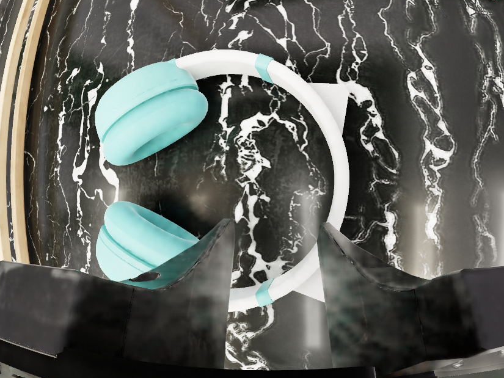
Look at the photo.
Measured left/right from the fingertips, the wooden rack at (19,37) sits thirty centimetres left.
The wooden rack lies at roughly twenty centimetres from the camera.
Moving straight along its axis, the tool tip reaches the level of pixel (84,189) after eight centimetres.
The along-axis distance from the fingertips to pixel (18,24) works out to twenty-two centimetres.
